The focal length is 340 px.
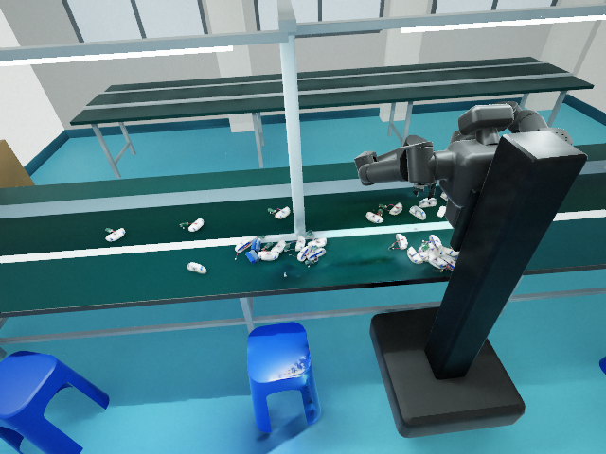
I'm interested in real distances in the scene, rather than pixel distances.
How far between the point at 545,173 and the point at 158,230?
168.1 centimetres

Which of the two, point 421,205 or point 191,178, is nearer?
point 421,205

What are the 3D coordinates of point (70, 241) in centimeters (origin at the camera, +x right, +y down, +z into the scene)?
(-121.1, 7.6, 175.5)

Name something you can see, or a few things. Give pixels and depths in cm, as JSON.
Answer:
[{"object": "grey strut", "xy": [289, 77], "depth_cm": 119.5}, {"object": "white strip", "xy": [196, 245], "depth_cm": 169.1}, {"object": "blue plastic stool", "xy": [267, 351], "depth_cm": 153.4}]

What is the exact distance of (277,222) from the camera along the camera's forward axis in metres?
1.796

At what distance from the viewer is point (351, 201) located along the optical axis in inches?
75.10

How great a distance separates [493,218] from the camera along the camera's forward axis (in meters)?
1.027

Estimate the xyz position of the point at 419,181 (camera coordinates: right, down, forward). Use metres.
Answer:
(0.394, -0.155, 1.134)

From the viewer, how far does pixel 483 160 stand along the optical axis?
105.7 centimetres

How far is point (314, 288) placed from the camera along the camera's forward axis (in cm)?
146.2

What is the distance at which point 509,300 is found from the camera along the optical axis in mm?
2049

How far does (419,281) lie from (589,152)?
1707mm

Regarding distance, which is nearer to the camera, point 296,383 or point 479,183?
point 479,183

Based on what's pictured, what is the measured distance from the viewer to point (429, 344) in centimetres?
163.9

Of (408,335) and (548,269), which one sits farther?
(408,335)

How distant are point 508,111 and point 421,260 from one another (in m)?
0.680

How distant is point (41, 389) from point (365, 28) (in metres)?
1.905

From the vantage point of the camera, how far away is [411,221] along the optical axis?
1.753 m
